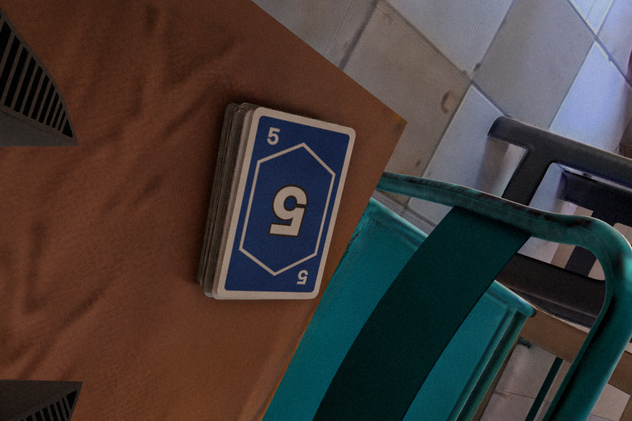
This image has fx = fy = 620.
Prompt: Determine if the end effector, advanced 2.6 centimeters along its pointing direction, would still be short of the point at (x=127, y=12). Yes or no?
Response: yes

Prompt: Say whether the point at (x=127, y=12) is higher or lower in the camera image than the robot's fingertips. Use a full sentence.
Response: In the camera image, the point at (x=127, y=12) appears higher than the robot's fingertips.

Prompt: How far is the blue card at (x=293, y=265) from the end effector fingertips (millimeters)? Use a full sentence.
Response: The straight-line distance between the gripper tips and the blue card at (x=293, y=265) is 126 millimeters.

